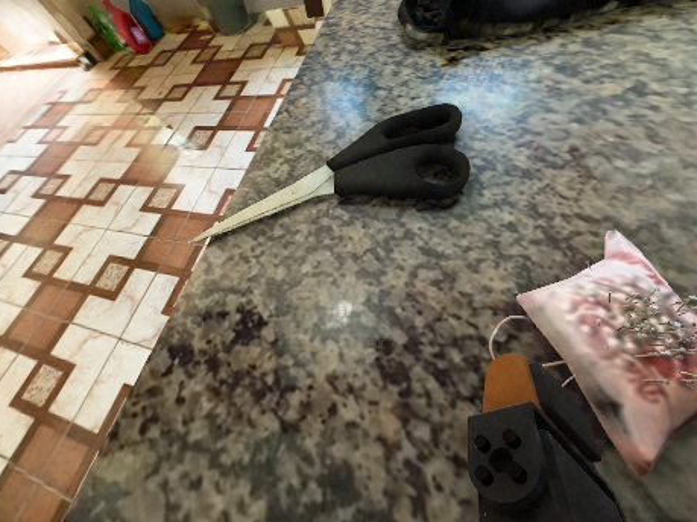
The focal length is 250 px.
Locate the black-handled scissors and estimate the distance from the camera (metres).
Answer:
(386,169), 0.167 metres

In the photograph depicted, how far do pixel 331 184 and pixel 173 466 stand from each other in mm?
182

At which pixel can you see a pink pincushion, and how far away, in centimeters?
[623, 401], 9.9 centimeters

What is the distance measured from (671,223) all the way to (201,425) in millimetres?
267

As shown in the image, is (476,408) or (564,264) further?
(564,264)

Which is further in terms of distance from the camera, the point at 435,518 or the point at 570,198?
the point at 570,198

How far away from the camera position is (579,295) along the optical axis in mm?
114

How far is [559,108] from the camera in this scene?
0.186 meters

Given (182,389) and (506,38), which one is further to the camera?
(506,38)

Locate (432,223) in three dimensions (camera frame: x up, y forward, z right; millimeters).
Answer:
(24, 160, 51)

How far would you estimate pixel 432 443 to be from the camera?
0.115 metres

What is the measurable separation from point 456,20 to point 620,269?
0.240 metres

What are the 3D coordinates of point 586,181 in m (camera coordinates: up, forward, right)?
(0.049, 0.160, 0.141)

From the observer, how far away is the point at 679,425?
96 millimetres

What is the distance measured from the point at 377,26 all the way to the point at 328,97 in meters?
0.121

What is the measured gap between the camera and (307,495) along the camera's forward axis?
0.367 feet

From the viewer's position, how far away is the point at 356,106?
0.710ft

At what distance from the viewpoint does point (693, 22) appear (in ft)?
0.674

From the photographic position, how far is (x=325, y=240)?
164 millimetres
